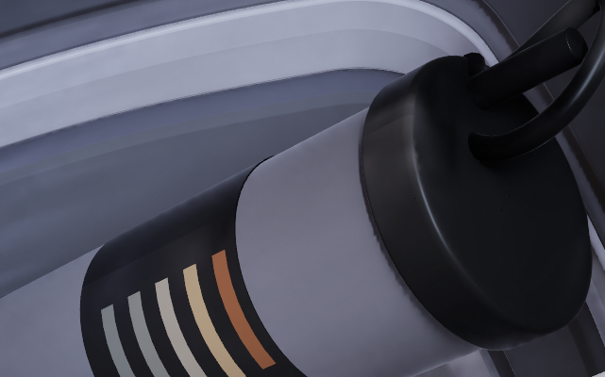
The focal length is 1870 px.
Query: hey which is further back, the point at x=345, y=33 or the point at x=545, y=204
Result: point at x=345, y=33
Query: What's the z-distance of the point at x=150, y=0 from the camera in inches? Number only.
Result: 18.3
Query: how about the point at x=234, y=371, is it farther than 12 inches from the camera
Answer yes or no.
Result: Yes
Query: Report the depth value at the point at x=556, y=279. Use inches. Number only.
Result: 15.5
Query: What is the depth value of the point at x=228, y=103 in inches? Number only.
Result: 19.2
